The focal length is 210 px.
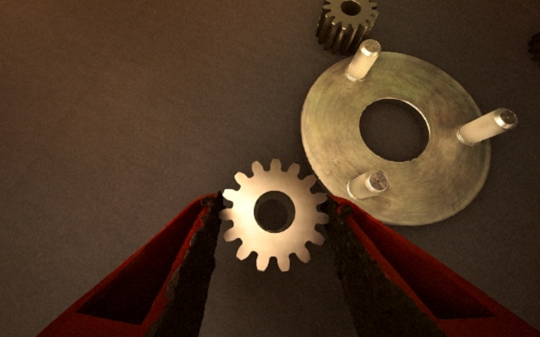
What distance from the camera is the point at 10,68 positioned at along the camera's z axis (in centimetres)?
17.0

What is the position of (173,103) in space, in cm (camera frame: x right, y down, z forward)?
(-7.8, -5.2, 16.4)

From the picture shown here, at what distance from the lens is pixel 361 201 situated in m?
0.140

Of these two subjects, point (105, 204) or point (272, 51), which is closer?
point (105, 204)

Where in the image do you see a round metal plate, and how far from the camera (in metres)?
(344, 84), 0.162 metres

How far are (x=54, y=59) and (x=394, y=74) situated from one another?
282 millimetres

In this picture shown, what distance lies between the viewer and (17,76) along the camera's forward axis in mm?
168

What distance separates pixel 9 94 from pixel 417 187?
32.1cm

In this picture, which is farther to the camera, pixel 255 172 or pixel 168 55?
pixel 168 55

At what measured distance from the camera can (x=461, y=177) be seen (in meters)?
0.145

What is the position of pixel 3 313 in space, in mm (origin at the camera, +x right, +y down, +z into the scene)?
(-166, 90, 126)

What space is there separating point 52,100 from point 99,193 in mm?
92

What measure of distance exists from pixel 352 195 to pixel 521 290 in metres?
0.121

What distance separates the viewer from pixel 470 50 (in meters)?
0.183

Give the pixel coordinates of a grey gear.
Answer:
(291, 233)

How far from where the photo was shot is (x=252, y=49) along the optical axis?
0.179 m

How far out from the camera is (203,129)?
0.159 meters

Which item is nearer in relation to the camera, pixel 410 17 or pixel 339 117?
pixel 339 117

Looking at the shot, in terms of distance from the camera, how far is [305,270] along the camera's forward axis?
13.6cm
